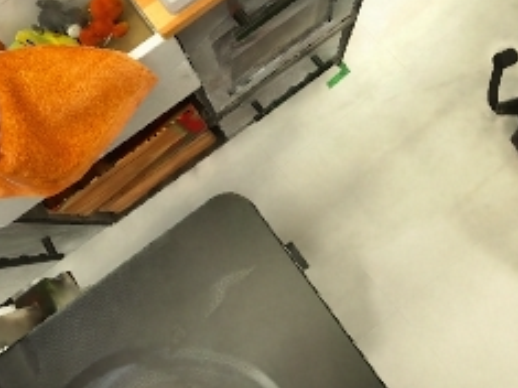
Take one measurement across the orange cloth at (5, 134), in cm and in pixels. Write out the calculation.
Physical size ≈ 16.0 cm
Opposite edges: (5, 46), (5, 198)
Size in pixels = 198 - 46 = 152 px
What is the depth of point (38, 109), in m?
0.38
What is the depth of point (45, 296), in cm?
24.9
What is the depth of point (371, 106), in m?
0.91
